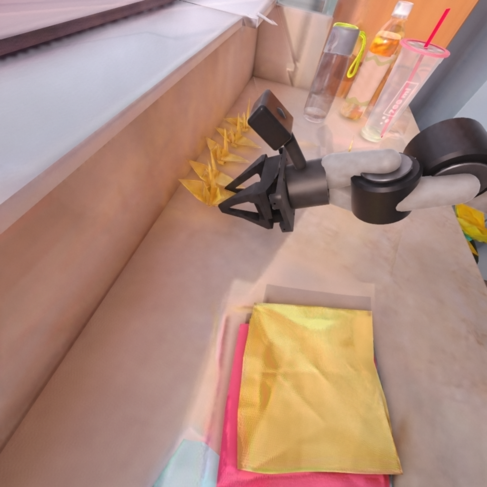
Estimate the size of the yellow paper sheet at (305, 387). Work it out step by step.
Actual size ≈ 14.8 cm
Edge pixels: (240, 387), (379, 388)
Size in pixels = √((379 − 240)² + (388 − 387)²) = 139 px
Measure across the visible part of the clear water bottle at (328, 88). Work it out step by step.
Actual size ≈ 6.4 cm
Edge pixels: (312, 83), (337, 91)
Size in pixels = √((337 − 312)² + (91 − 83)²) = 26 px
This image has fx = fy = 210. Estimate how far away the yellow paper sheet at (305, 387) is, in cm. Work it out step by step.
Distance = focal length × actual size / size in pixels = 210 × 14.8 / 139 = 22.4 cm
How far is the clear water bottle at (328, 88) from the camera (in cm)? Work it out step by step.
Distance = focal length × actual size / size in pixels = 210 × 6.4 / 26 = 51.7 cm
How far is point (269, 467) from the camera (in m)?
0.184
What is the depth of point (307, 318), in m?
0.259
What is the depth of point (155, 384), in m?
0.219
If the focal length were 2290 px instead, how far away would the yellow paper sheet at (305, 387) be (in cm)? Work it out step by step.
Distance = focal length × actual size / size in pixels = 2290 × 14.8 / 139 = 243.8 cm
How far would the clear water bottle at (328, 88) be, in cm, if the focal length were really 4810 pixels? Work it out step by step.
Distance = focal length × actual size / size in pixels = 4810 × 6.4 / 26 = 1184.0 cm
